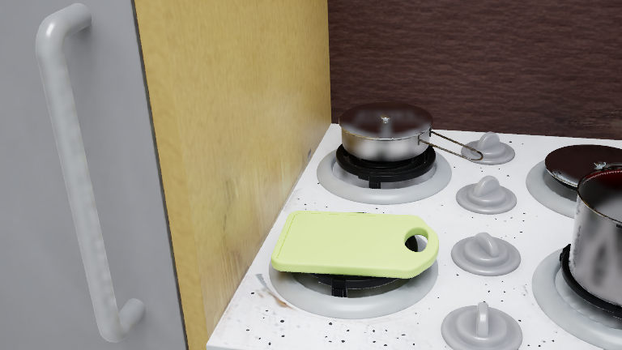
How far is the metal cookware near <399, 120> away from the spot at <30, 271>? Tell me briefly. The distance is about 361 mm.
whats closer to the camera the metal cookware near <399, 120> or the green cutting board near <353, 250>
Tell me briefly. The green cutting board is nearer the lens.
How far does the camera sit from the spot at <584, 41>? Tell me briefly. It's about 696 mm away.
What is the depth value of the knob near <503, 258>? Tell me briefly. 539 mm.
